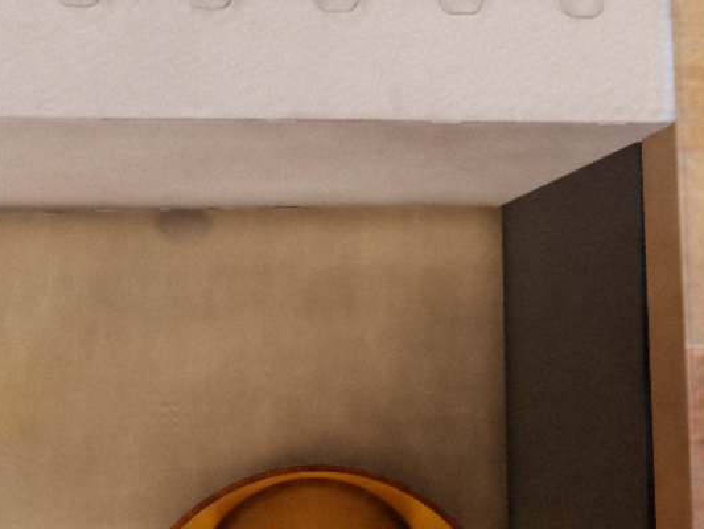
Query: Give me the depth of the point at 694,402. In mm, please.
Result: 114 mm.
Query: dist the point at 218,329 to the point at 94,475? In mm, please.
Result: 48 mm.
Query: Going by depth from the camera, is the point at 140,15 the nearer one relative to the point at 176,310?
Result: Yes.
